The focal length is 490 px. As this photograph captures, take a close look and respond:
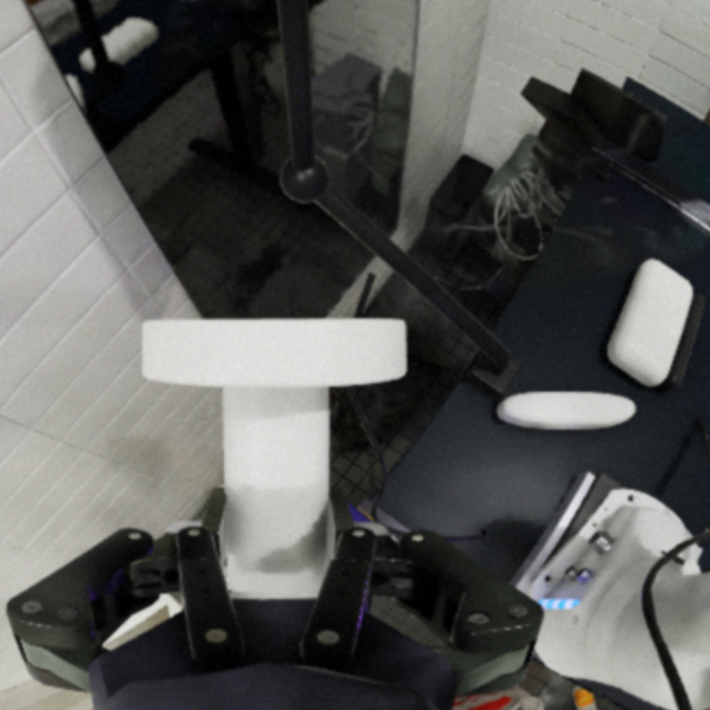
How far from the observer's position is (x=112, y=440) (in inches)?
27.50

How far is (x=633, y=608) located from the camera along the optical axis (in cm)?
32.3

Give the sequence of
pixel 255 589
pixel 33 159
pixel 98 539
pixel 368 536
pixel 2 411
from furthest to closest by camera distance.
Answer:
pixel 98 539 → pixel 2 411 → pixel 33 159 → pixel 255 589 → pixel 368 536

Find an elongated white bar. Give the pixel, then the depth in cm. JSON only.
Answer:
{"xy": [594, 406], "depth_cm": 54.7}

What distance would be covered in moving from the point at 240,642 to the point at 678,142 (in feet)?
3.352

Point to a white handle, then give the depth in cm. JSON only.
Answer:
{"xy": [271, 418], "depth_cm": 17.9}

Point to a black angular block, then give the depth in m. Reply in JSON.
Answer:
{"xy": [609, 106], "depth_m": 0.653}

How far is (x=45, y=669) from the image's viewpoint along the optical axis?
0.311ft

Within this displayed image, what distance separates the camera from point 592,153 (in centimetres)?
70.1

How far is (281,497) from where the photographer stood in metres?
0.181

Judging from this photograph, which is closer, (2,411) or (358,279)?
(2,411)

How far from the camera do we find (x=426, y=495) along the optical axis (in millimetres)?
550

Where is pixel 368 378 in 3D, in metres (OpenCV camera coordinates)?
(0.004, 0.007, 0.134)

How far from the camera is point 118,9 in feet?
0.908

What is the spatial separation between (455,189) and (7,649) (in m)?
1.986

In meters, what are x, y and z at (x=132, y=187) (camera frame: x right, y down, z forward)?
(-0.218, -0.160, 0.423)

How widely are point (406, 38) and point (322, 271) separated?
50.9cm

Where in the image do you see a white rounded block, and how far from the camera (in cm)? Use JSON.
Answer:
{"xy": [662, 308], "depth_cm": 57.3}

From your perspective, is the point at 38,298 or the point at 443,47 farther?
the point at 443,47

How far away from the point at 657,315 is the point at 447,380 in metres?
0.980

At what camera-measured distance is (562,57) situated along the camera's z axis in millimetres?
1029
